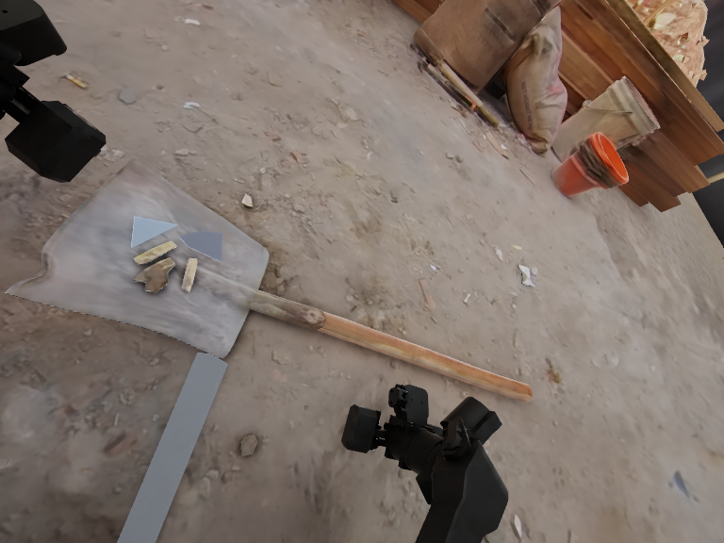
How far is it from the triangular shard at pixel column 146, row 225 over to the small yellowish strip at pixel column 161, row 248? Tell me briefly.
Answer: approx 4.0 cm
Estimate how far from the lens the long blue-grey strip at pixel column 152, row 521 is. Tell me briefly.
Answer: Roughly 36.4 cm from the viewpoint.
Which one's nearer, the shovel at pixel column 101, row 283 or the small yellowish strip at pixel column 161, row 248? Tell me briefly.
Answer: I'd say the shovel.
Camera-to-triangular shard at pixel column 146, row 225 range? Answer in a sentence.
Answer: The triangular shard at pixel column 146, row 225 sits about 43.0 cm away.
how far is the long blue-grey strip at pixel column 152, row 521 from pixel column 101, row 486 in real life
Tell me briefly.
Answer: Around 7.8 cm.
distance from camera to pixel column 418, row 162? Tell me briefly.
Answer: The depth is 93.1 cm.
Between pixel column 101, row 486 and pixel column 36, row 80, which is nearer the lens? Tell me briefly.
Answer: Pixel column 101, row 486 is the nearer one.
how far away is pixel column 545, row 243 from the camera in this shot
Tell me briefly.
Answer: 116.4 cm or so.
